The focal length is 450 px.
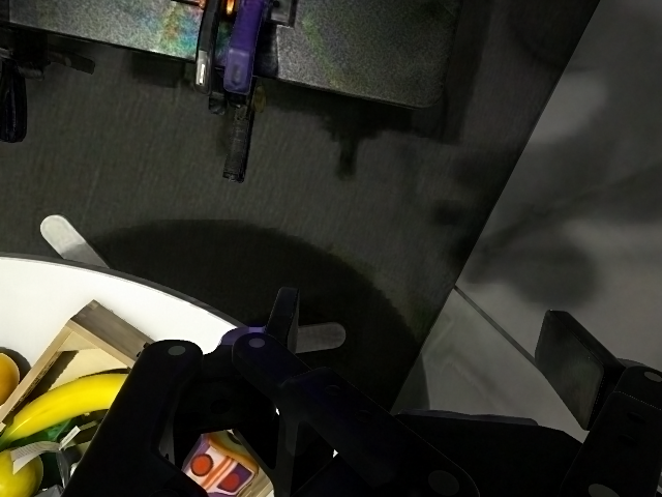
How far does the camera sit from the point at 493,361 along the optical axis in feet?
3.264

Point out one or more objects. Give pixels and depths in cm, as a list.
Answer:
- yellow banana (37, 416): 46.7 cm

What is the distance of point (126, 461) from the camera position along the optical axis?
0.243 ft

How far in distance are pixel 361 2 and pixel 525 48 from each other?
0.976 metres

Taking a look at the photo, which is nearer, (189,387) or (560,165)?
(189,387)

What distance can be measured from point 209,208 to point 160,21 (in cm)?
84.9

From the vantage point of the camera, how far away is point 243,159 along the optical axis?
0.495m

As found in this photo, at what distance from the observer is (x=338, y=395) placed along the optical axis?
0.087 m

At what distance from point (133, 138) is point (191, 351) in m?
1.179

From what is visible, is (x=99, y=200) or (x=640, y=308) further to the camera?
(x=99, y=200)

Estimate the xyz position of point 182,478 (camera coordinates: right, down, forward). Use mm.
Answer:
(-24, 37, 72)

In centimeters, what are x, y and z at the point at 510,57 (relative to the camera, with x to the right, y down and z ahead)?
(47.3, -50.3, 117.8)

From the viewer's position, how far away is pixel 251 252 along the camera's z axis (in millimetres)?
1242

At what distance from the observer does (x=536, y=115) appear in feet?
4.004

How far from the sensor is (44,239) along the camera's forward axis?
1.184m

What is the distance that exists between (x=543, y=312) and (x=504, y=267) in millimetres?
210

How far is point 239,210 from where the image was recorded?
1211 mm

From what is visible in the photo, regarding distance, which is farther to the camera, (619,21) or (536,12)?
(536,12)
